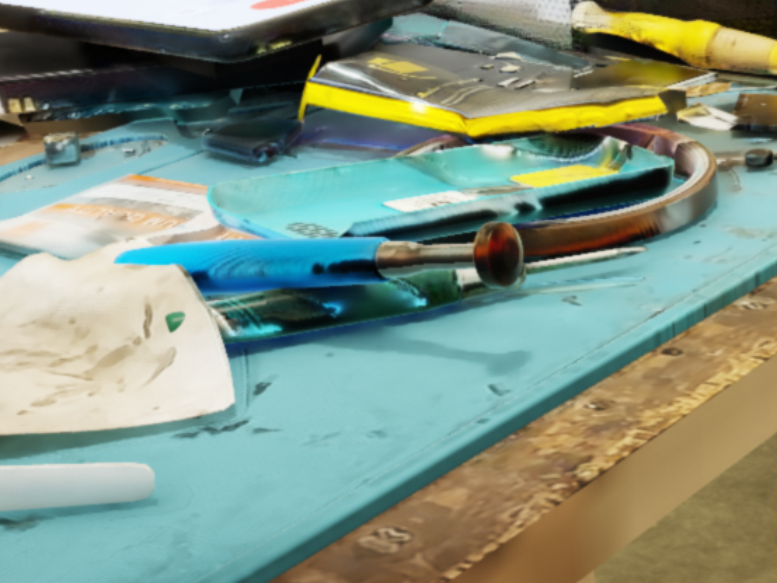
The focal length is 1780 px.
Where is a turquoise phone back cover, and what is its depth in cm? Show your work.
Position in the image: (348, 198)
Edge pixels: (221, 225), (672, 160)
Size in the image = sqrt((672 - 221)**2 + (225 - 160)**2) = 456 px
Actual size ~ 11.2 cm
Distance = focal length * actual size / size in the image = 1780 * 11.2 / 456 = 43.7 cm
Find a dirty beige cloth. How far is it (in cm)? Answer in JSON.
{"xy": [51, 369], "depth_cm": 36.8}
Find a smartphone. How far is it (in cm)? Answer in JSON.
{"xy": [208, 0], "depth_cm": 52.5}
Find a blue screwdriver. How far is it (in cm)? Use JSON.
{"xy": [299, 255], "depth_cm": 37.1}
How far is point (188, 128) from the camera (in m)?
0.54
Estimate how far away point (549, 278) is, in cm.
40.7
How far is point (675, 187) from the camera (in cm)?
46.1
